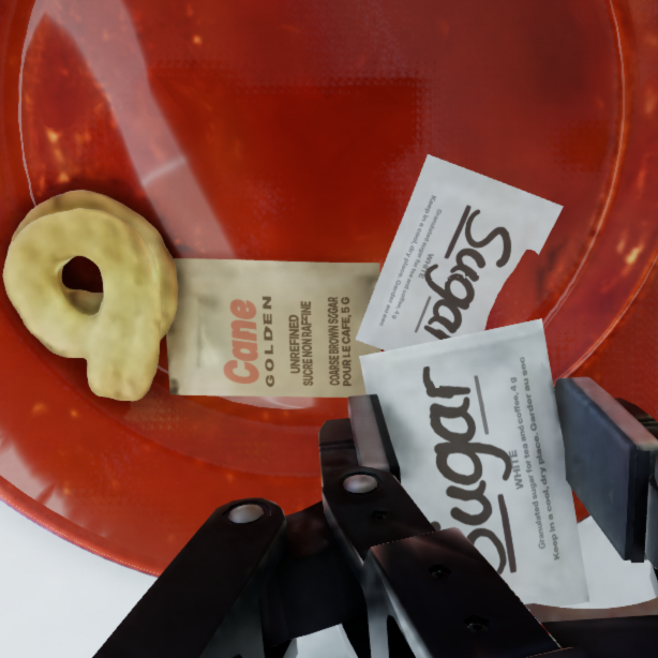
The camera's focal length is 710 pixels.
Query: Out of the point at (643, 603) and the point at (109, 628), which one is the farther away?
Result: point at (109, 628)
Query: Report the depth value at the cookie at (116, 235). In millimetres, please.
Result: 176
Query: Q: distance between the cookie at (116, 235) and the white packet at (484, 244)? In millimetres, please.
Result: 100
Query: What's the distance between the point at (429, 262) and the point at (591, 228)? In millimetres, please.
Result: 47
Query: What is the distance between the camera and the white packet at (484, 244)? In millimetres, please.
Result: 200
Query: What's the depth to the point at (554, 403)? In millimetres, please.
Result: 154
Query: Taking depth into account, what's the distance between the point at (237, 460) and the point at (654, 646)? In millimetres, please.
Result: 137
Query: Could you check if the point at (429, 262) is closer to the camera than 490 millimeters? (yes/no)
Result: Yes
